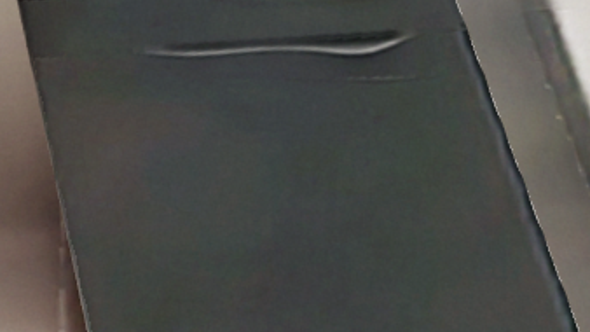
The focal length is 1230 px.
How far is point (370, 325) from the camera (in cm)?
17.2
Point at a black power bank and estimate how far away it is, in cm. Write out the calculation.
Location: (240, 51)
Opposite edges: (75, 272), (523, 176)
Apparent span = √((523 − 75)² + (272 − 176)²) = 458 px
Real span ≈ 6.7 cm
Distance = focal length × real span / apparent span = 1230 × 6.7 / 458 = 18.0 cm
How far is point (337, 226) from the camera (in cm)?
17.8
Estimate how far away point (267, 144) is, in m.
0.183
